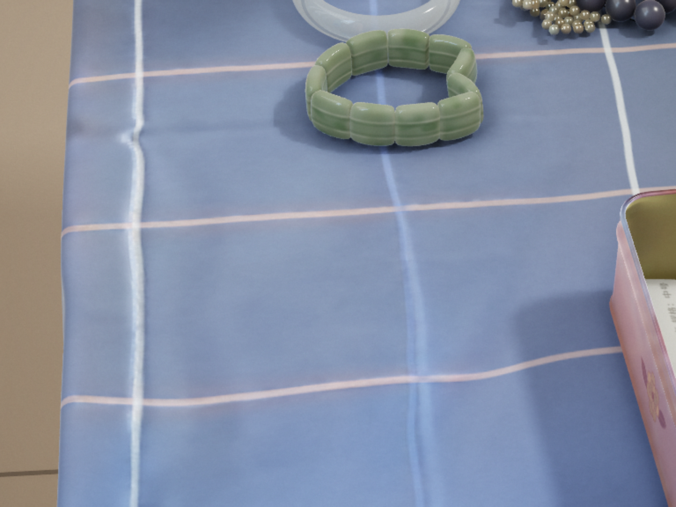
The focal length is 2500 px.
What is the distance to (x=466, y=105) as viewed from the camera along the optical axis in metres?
1.02

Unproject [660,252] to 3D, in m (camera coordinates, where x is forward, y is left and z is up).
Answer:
(0.961, -0.124, 0.001)

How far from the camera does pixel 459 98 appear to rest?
1.02m

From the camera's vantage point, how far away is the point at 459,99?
1020 mm

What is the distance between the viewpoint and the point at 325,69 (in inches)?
41.01

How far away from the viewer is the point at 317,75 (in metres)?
1.03

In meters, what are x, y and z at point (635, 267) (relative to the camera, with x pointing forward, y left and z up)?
(0.910, -0.109, -0.005)

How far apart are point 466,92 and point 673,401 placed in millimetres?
204

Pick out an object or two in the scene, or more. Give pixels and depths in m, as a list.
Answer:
- metallic bead chain (560, 7): 1.087 m
- green jade bracelet (337, 113): 1.022 m

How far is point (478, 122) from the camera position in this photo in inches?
40.56

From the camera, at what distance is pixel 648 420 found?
3.005 ft

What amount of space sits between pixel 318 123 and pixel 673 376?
226 millimetres

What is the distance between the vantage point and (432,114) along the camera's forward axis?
101.8 cm

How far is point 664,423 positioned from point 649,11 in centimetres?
24.9

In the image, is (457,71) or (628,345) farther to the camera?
(457,71)

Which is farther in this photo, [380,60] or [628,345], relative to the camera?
[380,60]

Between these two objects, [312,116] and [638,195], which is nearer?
[638,195]

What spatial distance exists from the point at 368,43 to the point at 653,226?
0.17 m
